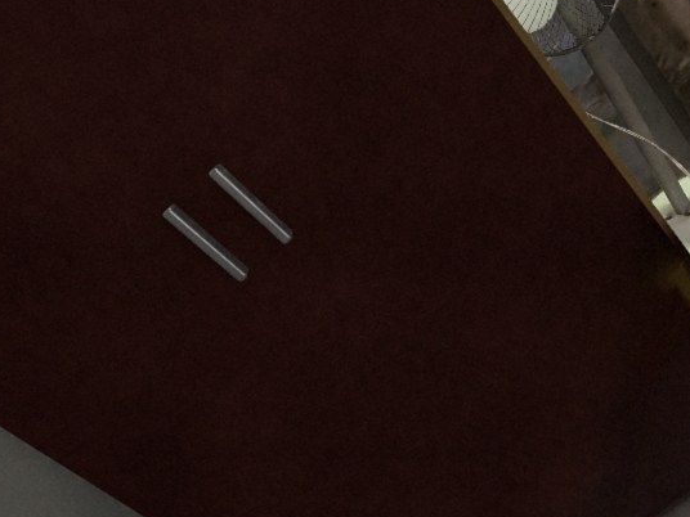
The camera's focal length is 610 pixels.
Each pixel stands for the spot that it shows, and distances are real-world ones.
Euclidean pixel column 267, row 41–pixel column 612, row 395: 74.6 cm.
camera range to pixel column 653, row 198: 167.5 cm.
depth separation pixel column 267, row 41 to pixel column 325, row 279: 12.6 cm.
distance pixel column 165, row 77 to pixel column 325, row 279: 32.4 cm.
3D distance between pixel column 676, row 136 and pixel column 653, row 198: 20.2 cm.
